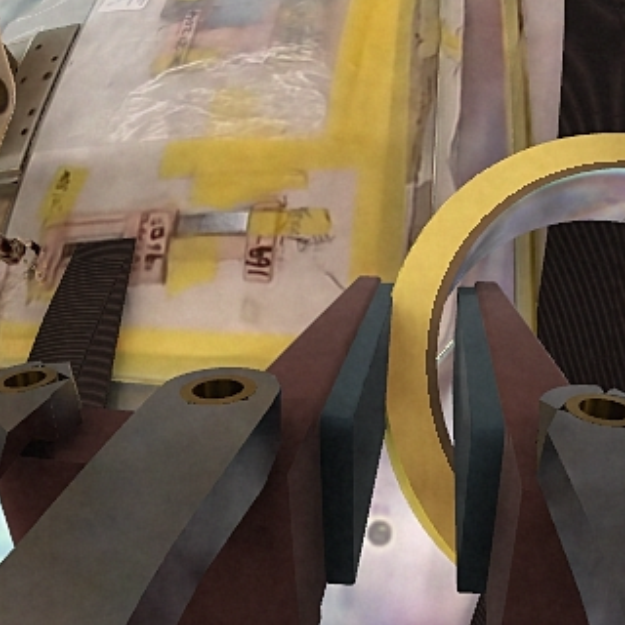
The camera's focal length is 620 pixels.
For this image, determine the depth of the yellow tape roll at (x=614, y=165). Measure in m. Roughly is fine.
About 0.10m.
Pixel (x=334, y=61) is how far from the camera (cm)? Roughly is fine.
Roughly 33cm from the viewpoint.
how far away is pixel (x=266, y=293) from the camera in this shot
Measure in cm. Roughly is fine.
Pixel (x=266, y=293) sits about 28cm away.
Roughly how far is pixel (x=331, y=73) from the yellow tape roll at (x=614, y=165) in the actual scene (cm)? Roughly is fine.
Roughly 25cm in a straight line.
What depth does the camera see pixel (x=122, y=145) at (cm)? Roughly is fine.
33cm, roughly.
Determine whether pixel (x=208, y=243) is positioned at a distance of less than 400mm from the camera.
yes
